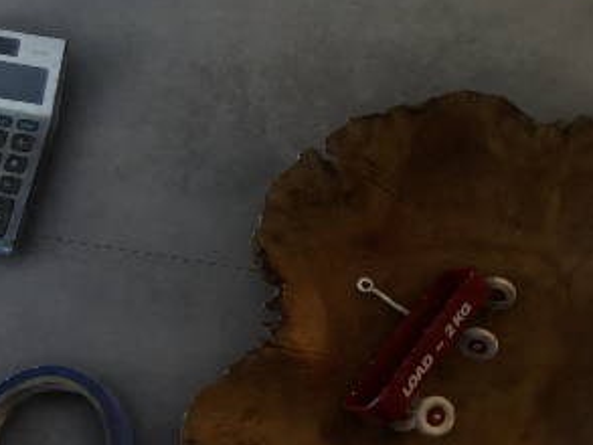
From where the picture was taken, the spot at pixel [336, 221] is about 654 mm away.
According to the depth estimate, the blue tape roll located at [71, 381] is 656 mm from the camera.
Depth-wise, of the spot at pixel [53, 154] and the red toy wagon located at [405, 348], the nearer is the red toy wagon located at [405, 348].
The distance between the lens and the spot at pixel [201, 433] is 612 mm.
